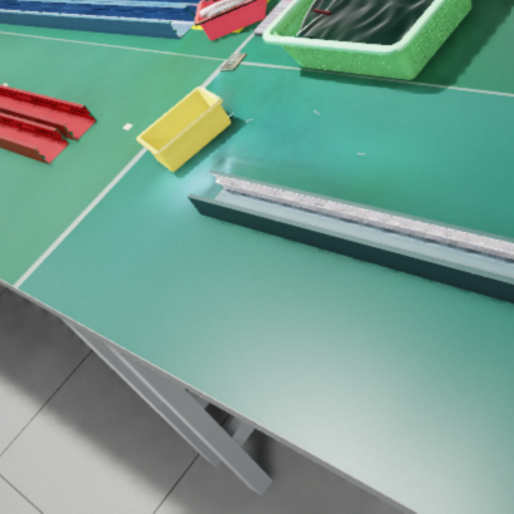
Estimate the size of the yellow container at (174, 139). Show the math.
Actual size ≈ 15.3 cm
Edges: (154, 155), (221, 99)
Size in the image = √((221 − 154)² + (155 − 99)²) = 87 px
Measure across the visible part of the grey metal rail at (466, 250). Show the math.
Actual size ≈ 7.3 cm
Edges: (456, 287), (473, 229)
Size in the image = √((473 − 456)² + (287 − 229)²) = 60 px
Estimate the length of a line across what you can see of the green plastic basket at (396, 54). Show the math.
Actual size ≈ 34.0 cm
Edges: (278, 15), (466, 15)
Size in the image = 466 − 278 = 188 px
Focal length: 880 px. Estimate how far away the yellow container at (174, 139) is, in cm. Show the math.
Depth = focal length × actual size ÷ size in the image = 880 × 15.3 ÷ 87 = 154.8 cm
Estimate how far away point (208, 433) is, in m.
1.784
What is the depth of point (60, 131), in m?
1.819
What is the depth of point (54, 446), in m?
2.326
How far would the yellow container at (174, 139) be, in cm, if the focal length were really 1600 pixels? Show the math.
Depth = focal length × actual size ÷ size in the image = 1600 × 15.3 ÷ 87 = 281.4 cm
